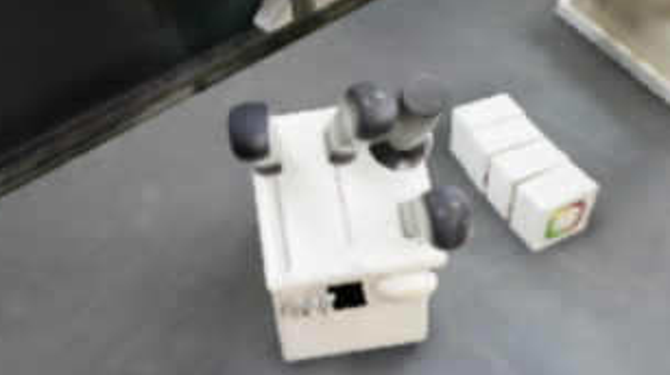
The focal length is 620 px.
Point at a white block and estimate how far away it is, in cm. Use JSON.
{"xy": [533, 166], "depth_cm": 34.6}
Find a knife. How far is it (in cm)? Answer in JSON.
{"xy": [441, 216], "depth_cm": 18.1}
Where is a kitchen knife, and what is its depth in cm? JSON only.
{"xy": [361, 118], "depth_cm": 19.2}
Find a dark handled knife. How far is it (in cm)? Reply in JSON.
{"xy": [245, 121], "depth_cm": 19.1}
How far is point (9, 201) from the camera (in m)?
0.426
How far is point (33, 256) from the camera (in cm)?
38.8
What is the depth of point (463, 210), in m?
0.181
